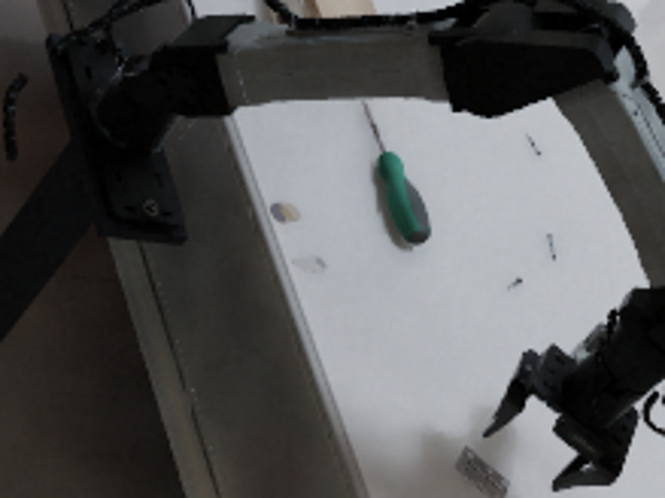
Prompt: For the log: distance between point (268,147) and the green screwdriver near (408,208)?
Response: 0.15 metres

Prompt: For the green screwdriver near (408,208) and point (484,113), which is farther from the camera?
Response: the green screwdriver near (408,208)

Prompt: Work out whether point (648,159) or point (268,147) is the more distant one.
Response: point (268,147)

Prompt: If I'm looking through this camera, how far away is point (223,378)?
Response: 1.60 metres

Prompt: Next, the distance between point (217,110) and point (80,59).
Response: 0.17 metres

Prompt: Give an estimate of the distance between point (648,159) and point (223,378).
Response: 0.54 metres

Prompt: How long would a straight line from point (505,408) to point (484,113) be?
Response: 0.28 metres

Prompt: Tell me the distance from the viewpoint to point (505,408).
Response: 1.39 metres

